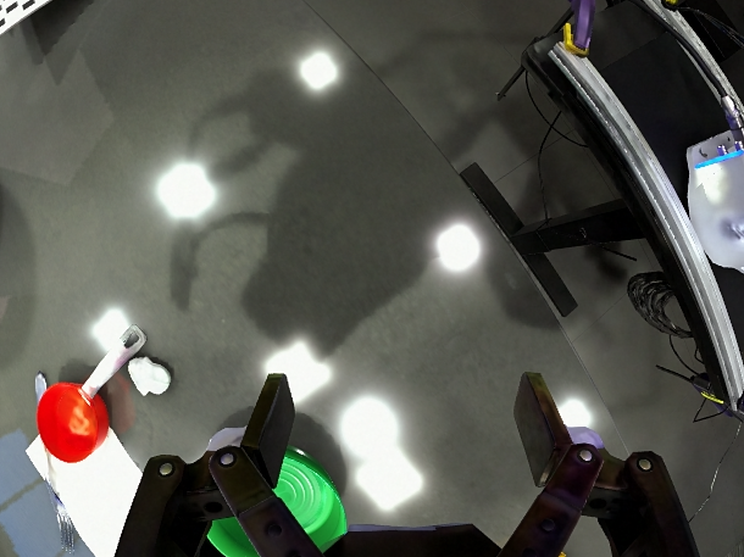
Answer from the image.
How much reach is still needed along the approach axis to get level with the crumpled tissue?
It's 8.9 cm.
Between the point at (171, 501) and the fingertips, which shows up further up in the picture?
In the picture, the fingertips appear further up.
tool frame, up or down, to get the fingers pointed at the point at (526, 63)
For pointing at the point at (526, 63), the required vertical shift in the tool frame is up.
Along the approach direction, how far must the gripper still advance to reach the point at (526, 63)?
It's 37.0 cm.
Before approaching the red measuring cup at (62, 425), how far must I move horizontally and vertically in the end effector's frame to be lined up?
The sideways and vertical offset from the gripper's axis to the red measuring cup at (62, 425) is 31.8 cm left and 12.4 cm down.
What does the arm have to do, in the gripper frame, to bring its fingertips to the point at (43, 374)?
The TCP reaches the point at (43, 374) after a tool-frame translation of 35.2 cm left, 8.8 cm down and 8.4 cm forward.
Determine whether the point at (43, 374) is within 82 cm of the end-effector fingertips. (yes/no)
yes
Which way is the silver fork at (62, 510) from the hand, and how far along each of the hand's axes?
It needs 37.8 cm left, 23.3 cm down and 1.6 cm forward.
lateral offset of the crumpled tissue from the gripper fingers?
It comes to 21.1 cm left.
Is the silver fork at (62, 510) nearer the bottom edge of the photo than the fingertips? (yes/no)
Yes.
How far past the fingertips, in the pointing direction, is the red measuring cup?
5.4 cm from the fingertips.
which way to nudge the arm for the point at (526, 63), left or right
That's right.
